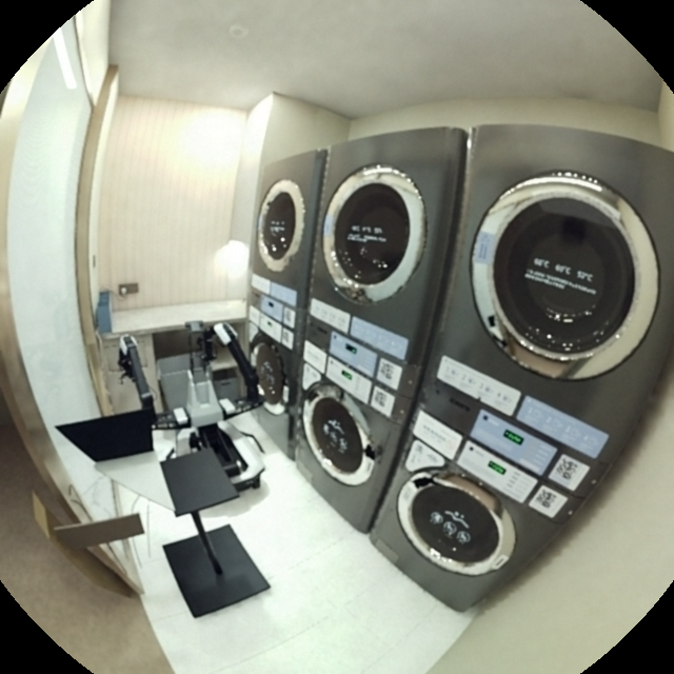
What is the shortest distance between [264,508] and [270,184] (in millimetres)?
1998

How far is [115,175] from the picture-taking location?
1.44 metres

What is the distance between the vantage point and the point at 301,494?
1630mm

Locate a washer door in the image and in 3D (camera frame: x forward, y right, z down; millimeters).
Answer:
(354,462), at (1331, 86, 626)

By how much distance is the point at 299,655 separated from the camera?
2.181ft

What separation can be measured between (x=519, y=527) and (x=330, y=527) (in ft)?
3.58

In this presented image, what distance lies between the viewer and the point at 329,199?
1.21 m

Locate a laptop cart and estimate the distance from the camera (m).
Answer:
(125, 445), 0.748 m

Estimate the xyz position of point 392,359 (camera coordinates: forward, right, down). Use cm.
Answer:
(106.0, 20.8, 8.5)

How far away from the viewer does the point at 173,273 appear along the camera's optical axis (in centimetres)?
204.8

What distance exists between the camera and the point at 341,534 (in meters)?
1.37

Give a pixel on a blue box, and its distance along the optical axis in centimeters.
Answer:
(107, 323), 142.4 centimeters

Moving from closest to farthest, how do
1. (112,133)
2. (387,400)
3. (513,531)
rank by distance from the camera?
(513,531) → (387,400) → (112,133)

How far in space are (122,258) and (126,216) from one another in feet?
1.08

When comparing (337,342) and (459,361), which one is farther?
(337,342)

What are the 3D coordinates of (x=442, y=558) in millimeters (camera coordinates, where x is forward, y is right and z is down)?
(936, 466, 976)

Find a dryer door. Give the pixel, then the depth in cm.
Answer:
(553, 296), 60.1 cm

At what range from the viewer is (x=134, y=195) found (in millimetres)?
1602

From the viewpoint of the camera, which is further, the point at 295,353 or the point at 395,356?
the point at 295,353

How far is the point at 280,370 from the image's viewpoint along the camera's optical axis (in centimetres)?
174.8

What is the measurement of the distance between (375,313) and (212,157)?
197.4 centimetres
